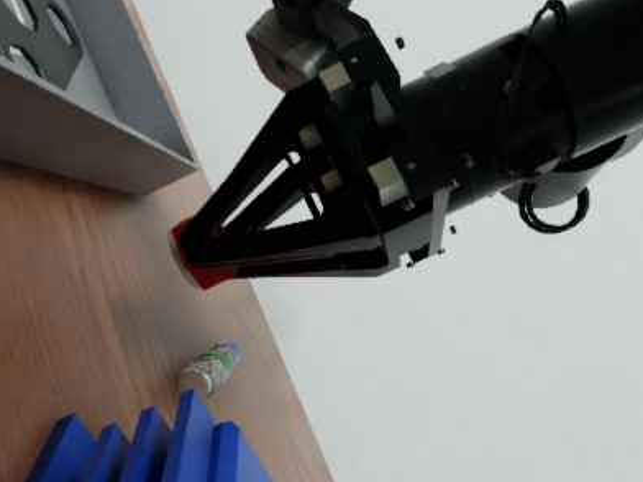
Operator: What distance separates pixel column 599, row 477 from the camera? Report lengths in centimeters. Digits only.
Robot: 52.8
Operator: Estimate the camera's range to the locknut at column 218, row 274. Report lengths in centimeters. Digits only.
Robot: 23.6
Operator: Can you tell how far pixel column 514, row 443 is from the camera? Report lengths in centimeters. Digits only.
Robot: 54.0
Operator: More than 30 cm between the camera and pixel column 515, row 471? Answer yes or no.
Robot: Yes
